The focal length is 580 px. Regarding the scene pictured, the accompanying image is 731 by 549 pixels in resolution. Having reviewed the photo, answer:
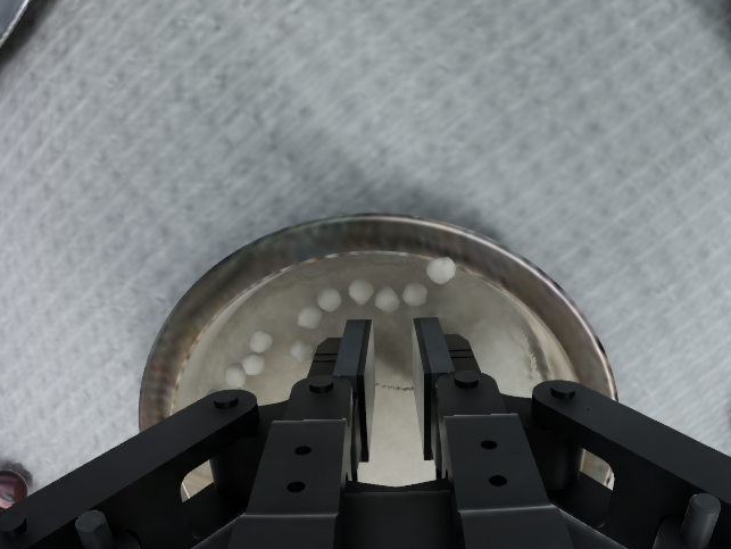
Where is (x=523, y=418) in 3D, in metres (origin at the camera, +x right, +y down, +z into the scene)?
(0.030, 0.028, 0.106)

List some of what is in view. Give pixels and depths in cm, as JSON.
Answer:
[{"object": "steel bowl", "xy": [297, 251], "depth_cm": 13.5}]

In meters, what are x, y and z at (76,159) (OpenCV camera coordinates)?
(-0.093, -0.039, 0.169)

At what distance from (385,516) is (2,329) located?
178mm

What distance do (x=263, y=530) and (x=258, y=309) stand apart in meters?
0.10

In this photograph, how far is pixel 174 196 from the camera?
171 mm

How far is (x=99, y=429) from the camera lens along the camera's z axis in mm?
195

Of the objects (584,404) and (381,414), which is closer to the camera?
(584,404)

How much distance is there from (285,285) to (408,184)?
0.05 m

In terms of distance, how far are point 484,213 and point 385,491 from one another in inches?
4.17

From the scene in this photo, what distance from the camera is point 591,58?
0.507 feet

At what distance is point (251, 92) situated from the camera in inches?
6.37

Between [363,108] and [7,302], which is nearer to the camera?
[363,108]

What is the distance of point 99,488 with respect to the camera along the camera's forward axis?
80mm

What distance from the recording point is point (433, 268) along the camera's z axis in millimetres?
131

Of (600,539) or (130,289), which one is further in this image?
(130,289)

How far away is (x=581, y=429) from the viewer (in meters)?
0.09

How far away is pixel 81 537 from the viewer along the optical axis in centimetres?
7.1
